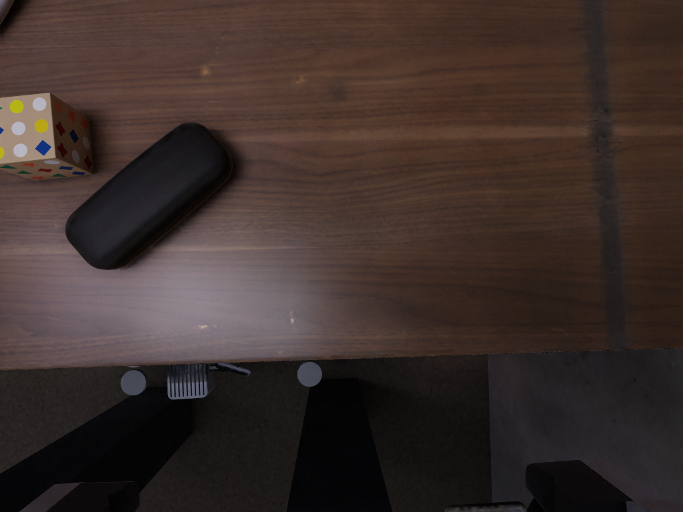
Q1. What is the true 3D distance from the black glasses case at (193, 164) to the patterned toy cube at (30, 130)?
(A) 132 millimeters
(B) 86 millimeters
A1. (A)

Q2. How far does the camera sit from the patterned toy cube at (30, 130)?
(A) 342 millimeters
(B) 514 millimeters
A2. (A)

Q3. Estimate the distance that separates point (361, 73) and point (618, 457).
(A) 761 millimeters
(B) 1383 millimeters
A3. (A)

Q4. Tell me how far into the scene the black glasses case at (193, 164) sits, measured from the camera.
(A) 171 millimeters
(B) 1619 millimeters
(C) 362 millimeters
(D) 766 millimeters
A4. (C)

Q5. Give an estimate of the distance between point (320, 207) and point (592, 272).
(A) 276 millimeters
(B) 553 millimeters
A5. (A)

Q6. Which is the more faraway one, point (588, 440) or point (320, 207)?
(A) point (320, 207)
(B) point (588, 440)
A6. (B)

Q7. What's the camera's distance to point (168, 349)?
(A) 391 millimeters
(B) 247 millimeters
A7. (A)

